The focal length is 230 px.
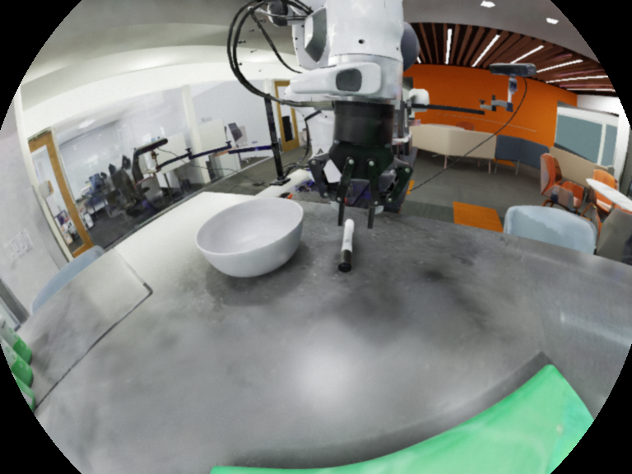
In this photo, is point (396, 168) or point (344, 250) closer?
point (396, 168)

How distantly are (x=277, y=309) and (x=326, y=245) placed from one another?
144mm

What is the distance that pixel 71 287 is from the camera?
33.3 cm

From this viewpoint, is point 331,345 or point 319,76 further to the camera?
point 331,345

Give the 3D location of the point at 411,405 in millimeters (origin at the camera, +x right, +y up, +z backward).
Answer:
(83, -147, -151)

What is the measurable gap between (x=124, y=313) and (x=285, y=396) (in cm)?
30.4

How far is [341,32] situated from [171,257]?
0.466 meters

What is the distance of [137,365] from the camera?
0.195 m

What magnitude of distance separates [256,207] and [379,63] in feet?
1.030

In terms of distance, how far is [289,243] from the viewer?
11.76 inches

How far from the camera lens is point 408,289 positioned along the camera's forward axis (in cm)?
27.2

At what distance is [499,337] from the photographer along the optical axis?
0.181 metres

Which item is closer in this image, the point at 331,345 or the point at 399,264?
the point at 331,345

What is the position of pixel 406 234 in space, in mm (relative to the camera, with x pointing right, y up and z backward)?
(156, 5, -377)

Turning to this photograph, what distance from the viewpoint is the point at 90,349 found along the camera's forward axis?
0.203m

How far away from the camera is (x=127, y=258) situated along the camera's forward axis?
0.417 meters

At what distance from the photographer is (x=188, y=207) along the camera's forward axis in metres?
0.629
